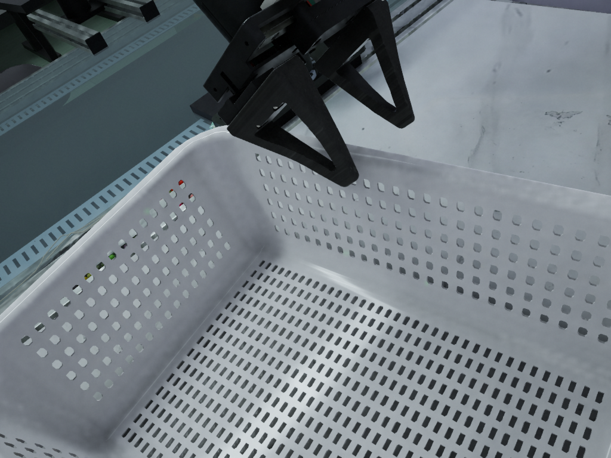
What's the camera depth reading for the white plastic basket located at (98, 429), in cm? A rough figure will do. approx. 36 centimeters
Give me the range from the camera to the surface at (493, 222). [cm] A rough figure will do. approx. 29 centimeters
Using depth, how far is the surface at (474, 340) from the surface at (308, 282), in cm? A rough figure will do. approx. 13 centimeters
Which has the larger distance to the camera, the surface at (260, 448) or the surface at (308, 282)? the surface at (308, 282)
Estimate the camera's range to the surface at (491, 205). [cm] A rough figure will do. approx. 28 centimeters
The surface at (309, 270) or the surface at (266, 73): which one is farther away from the camera? the surface at (309, 270)
How far is the surface at (474, 340) from me, looking through this camera, in cm? A rough figure will do. approx. 33 centimeters
Can you measure the surface at (491, 205) to the white plastic basket located at (98, 429), in cm? A rough figure will do. approx. 30 centimeters
